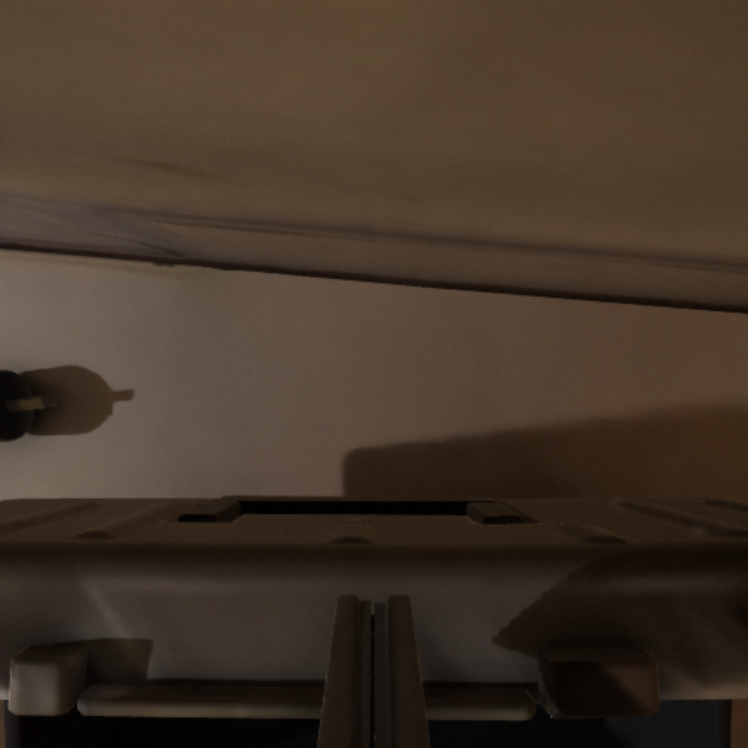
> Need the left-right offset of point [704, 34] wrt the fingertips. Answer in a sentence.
My estimate is 43 millimetres right.
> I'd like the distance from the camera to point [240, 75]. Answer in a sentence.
The camera is 116 millimetres from point [240, 75].
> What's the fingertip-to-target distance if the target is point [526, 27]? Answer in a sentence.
It measures 107 millimetres.
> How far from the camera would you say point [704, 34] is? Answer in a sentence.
Its depth is about 89 millimetres.
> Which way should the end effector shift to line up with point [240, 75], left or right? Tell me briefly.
Going by the photo, left.
